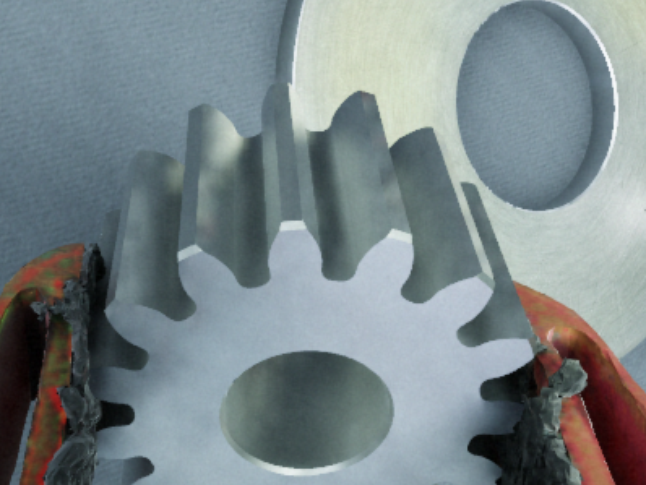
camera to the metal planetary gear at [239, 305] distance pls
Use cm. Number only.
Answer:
8.2
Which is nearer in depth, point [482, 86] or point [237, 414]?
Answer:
point [237, 414]
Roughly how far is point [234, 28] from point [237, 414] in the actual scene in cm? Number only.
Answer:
12.7
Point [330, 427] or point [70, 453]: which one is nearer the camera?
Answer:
point [70, 453]
